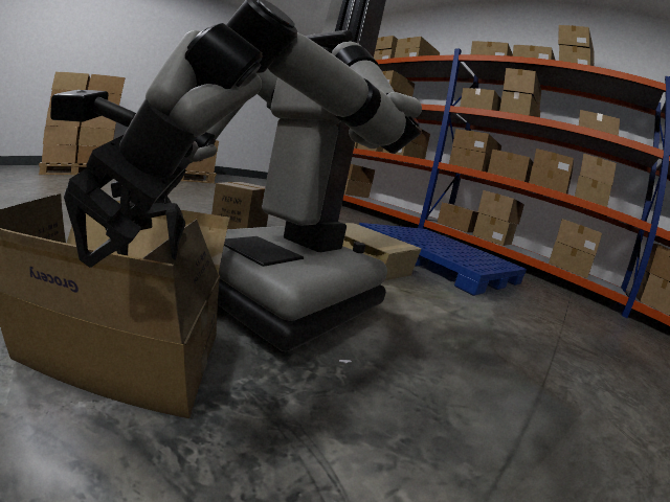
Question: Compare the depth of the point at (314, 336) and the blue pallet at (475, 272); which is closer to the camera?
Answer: The point at (314, 336)

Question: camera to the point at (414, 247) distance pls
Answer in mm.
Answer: 1534 mm

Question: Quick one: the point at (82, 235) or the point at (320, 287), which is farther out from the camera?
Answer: The point at (320, 287)

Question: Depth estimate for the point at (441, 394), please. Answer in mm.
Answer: 661 mm

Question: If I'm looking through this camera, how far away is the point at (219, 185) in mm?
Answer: 1557 mm

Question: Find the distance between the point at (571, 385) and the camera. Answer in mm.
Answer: 731 mm

